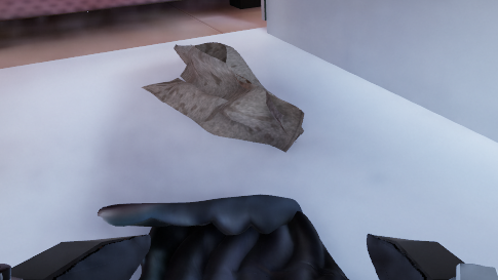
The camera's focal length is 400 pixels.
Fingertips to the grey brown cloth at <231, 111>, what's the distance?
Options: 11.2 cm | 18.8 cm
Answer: 18.8 cm
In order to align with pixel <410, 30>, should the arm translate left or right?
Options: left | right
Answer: right
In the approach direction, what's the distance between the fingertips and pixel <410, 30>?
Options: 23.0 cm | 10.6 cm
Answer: 23.0 cm
